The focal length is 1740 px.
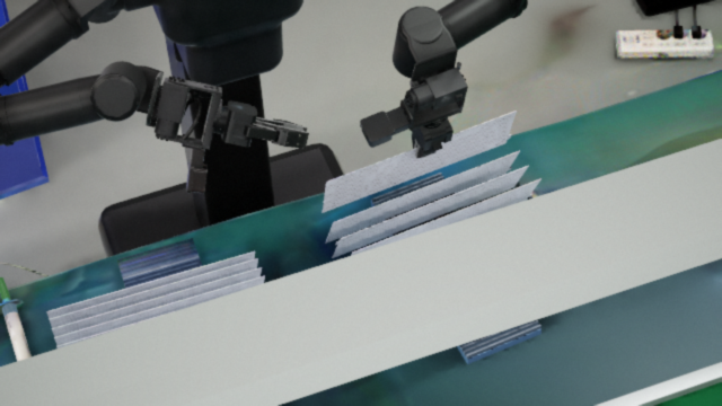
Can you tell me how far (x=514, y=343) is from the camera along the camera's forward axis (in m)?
3.052

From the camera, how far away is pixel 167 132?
2.797 m

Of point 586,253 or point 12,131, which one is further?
point 12,131

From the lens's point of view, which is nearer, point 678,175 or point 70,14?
point 678,175

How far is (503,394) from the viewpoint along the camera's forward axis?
2993 millimetres

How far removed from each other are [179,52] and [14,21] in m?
0.395

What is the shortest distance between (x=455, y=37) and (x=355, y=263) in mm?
1652

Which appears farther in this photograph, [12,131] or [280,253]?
[280,253]

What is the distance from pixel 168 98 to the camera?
278.0 centimetres

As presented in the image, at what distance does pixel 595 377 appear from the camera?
9.868 ft

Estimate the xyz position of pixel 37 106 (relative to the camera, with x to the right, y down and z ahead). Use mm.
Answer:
(-513, -153, 2764)

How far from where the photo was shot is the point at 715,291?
311.2 centimetres

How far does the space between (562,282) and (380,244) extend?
1.779 meters

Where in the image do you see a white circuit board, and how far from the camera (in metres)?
[484,140], 3.171 metres

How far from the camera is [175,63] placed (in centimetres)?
346.6

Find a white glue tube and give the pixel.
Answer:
[18, 340]

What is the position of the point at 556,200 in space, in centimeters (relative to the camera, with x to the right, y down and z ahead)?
(15.0, -0.2, 133.3)

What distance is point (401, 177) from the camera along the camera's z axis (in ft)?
10.346

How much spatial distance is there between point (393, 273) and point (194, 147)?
1.548 meters
